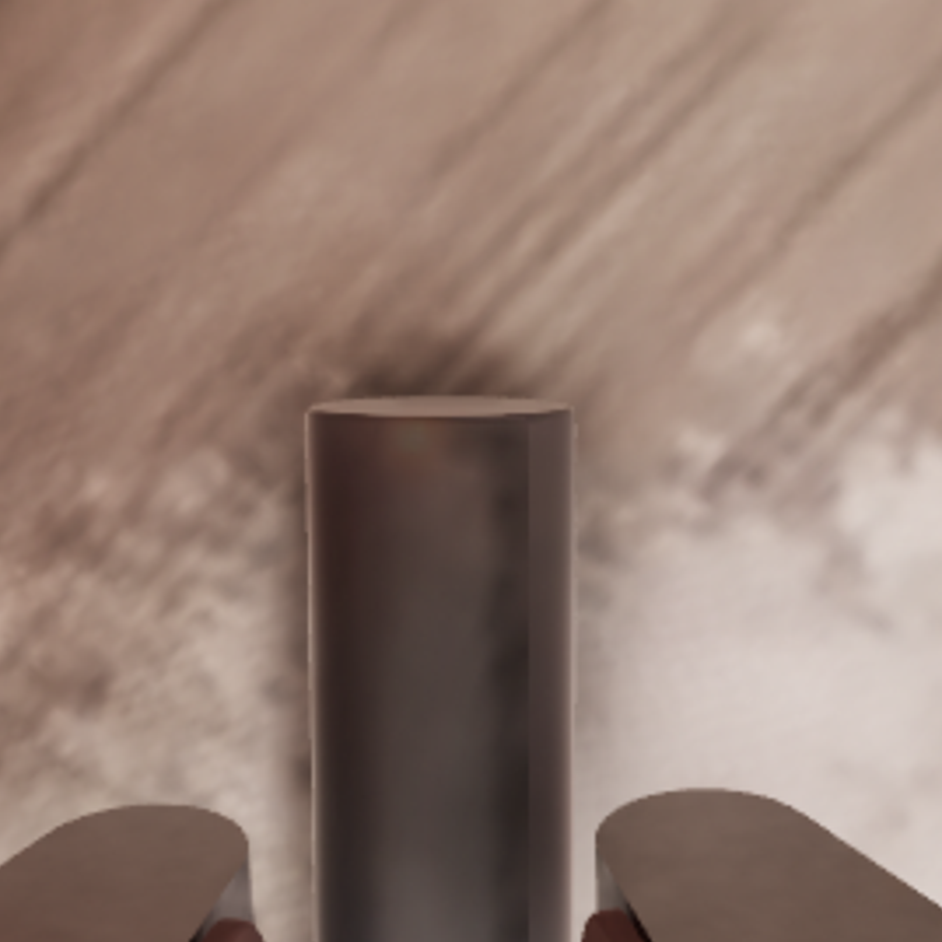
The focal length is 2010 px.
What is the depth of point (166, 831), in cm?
18.9
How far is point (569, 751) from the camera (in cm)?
22.6
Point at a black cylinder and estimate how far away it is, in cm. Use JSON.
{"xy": [456, 541], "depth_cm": 21.3}
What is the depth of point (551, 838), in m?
0.22
